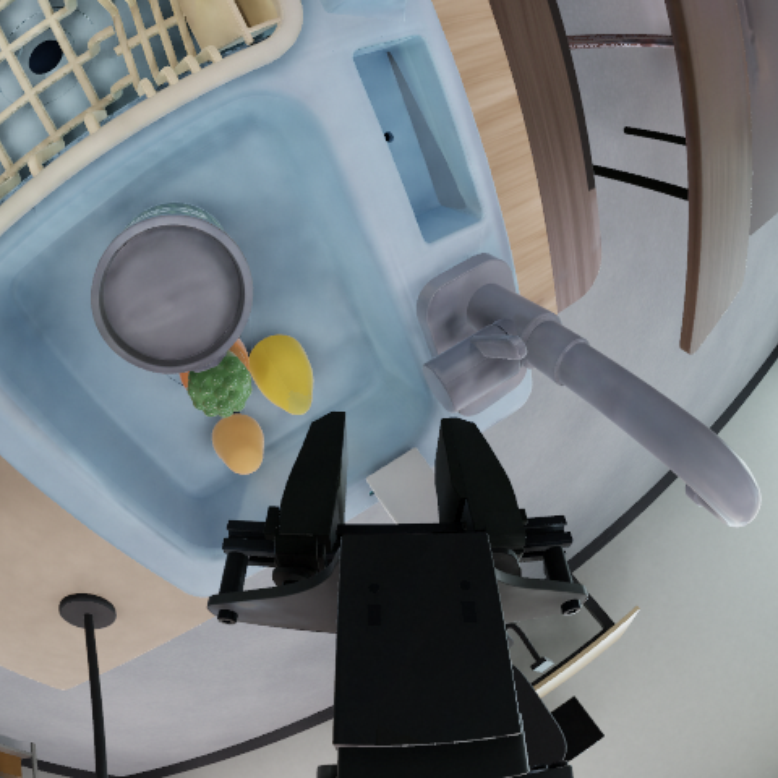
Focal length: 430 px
Sideways move to line up with the gray toy faucet spout at [569, 365], please.
(A) right 6.9cm
(B) left 6.9cm
A

In the photo, does the orange yellow toy food at [247, 449] appear to the left of the hand?
(A) No
(B) Yes
B

gripper axis vs the gray toy faucet knob at [496, 363]: inside 3cm?
(A) No
(B) Yes
A

